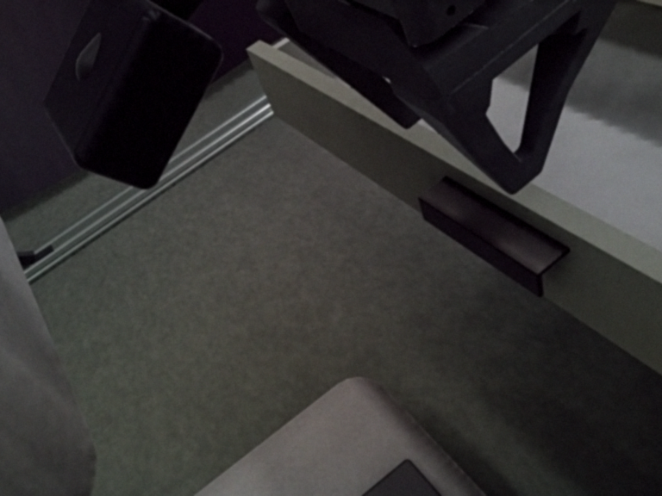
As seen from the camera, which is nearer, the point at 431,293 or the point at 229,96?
the point at 431,293

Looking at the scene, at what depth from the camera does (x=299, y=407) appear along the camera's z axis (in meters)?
0.945

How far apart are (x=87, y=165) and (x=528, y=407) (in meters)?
0.799

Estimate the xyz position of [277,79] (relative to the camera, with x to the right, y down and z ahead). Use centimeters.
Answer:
(-3.5, -11.0, 41.9)

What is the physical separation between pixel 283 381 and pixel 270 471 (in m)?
0.312

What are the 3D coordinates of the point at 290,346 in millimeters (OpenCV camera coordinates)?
(-65, 157, 1024)

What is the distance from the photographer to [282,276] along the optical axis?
1131 millimetres

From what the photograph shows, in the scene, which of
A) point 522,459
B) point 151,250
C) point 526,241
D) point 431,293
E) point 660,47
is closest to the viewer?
point 526,241

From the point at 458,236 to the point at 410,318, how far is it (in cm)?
71.2

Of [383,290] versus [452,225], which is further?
[383,290]

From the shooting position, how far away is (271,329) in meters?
1.058

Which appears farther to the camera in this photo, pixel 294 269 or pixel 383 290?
pixel 294 269

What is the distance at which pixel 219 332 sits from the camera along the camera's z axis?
1085mm

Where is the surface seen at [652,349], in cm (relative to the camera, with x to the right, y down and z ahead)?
(12.5, 4.0, 25.9)

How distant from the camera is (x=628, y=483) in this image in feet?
2.486

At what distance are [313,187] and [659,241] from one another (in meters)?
0.993

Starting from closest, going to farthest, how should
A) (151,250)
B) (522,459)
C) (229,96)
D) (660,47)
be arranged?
(660,47) → (522,459) → (151,250) → (229,96)

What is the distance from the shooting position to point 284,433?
0.702 meters

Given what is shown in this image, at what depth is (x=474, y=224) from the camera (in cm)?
28.4

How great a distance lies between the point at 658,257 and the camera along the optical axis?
0.774 feet

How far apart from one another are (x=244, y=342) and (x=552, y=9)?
942 mm

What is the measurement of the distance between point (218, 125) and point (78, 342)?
1.944 feet

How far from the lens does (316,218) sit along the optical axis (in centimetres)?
120.6
